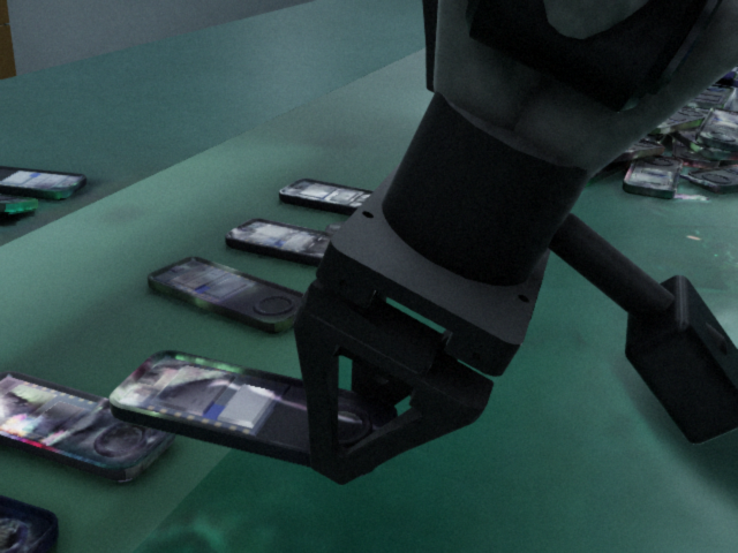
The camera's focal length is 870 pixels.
Find the distance between the spot at (119, 77) and the camera. (in centimeters)
=> About 113.0 cm.
Which is closer: the spot at (152, 220), the spot at (234, 371)?
=> The spot at (234, 371).
Camera distance of the spot at (151, 225)? (in centimeters)
=> About 68.2 cm.
Give the depth of the spot at (20, 133) relative to the camera. (in centimeters)
=> About 89.0 cm.
What depth does the camera see the spot at (544, 58) at? (in centimeters)
=> About 22.0 cm.
Estimate depth: the spot at (496, 327). (in centimeters)
=> About 25.7 cm.
Find the distance between the spot at (496, 327) and the spot at (152, 220). (in centimeters)
=> About 48.5 cm.
